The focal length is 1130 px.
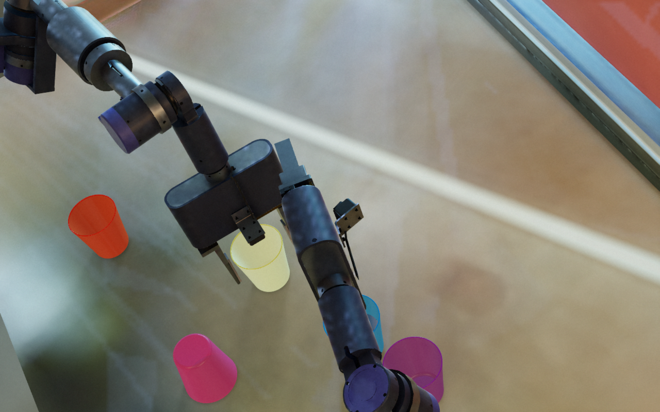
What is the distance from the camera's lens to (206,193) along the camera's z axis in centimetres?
148.7

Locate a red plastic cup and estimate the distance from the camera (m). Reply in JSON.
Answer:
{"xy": [108, 227], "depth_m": 1.731}

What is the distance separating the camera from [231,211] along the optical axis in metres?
1.52

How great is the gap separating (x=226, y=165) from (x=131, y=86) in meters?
0.16

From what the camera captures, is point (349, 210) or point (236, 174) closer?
point (349, 210)

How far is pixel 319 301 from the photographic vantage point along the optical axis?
121.0cm

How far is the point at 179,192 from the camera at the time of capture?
1505mm

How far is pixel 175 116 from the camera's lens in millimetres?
1399

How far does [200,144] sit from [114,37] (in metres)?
0.19

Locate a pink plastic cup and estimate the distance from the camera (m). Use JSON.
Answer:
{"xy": [204, 363], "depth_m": 1.543}

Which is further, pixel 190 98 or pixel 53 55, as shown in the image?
pixel 53 55

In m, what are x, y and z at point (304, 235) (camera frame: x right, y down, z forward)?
(-0.026, 0.031, 1.182)

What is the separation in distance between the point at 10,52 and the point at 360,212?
0.65 m

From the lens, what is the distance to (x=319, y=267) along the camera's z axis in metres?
1.21

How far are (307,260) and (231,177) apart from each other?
1.085 feet

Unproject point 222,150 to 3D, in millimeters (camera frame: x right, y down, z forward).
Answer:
(-140, -72, 1473)

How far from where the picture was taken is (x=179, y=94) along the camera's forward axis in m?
1.39

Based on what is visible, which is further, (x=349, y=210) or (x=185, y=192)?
(x=185, y=192)

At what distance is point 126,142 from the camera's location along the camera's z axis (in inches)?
54.08
